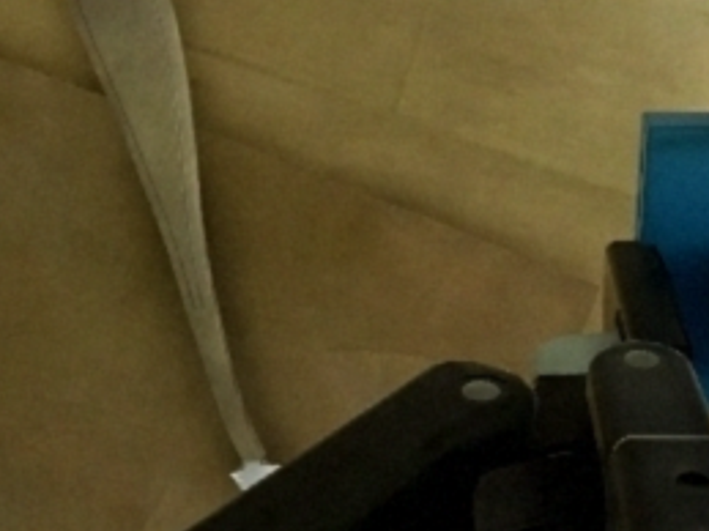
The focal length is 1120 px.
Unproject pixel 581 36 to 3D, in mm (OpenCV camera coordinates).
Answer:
(44, -44, 213)

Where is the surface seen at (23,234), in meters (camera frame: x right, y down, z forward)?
(-0.067, -0.006, 0.245)

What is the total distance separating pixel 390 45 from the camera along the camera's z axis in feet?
0.723

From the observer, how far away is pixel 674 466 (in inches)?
3.70

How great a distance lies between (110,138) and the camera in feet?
0.773

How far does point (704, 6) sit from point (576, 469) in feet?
0.401

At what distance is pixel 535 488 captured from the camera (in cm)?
11.6

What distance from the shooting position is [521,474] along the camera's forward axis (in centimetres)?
11.5

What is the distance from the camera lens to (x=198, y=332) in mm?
240

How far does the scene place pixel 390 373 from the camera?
0.248m

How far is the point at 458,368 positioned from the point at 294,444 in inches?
5.65

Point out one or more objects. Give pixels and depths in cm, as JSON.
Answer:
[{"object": "metal cutlery", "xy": [162, 130], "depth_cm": 23.0}]

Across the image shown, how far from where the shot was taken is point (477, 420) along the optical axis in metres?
0.111
